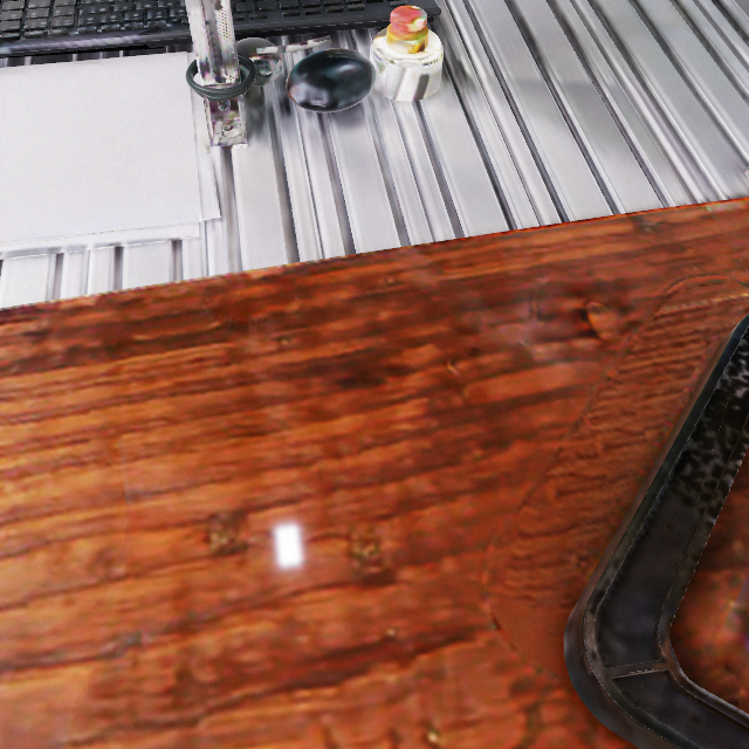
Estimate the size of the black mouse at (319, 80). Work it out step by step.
Actual size ≈ 7.0 cm
Edge pixels: (287, 80), (375, 80)
Apparent size = 375 − 287 = 88 px
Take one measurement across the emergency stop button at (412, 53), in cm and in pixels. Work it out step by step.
Actual size ≈ 6.0 cm
Edge pixels: (369, 53), (443, 53)
Apparent size = 443 − 369 = 74 px
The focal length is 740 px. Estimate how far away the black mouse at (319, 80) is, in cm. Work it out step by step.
Depth = focal length × actual size ÷ apparent size = 740 × 7.0 ÷ 88 = 58.9 cm
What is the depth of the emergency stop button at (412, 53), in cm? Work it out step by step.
Depth = focal length × actual size ÷ apparent size = 740 × 6.0 ÷ 74 = 60.0 cm
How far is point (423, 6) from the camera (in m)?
0.656
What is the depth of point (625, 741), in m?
0.340
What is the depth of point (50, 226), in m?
0.519
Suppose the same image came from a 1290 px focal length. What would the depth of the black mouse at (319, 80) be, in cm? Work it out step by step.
Depth = focal length × actual size ÷ apparent size = 1290 × 7.0 ÷ 88 = 102.6 cm
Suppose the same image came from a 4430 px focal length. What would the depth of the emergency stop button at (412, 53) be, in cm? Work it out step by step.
Depth = focal length × actual size ÷ apparent size = 4430 × 6.0 ÷ 74 = 359.2 cm
